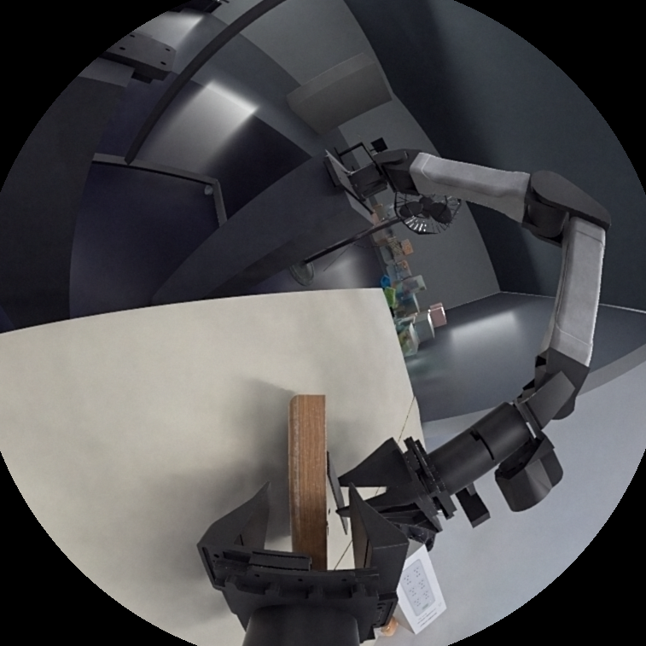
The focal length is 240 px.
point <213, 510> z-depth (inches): 5.7
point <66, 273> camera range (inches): 7.3
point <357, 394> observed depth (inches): 16.8
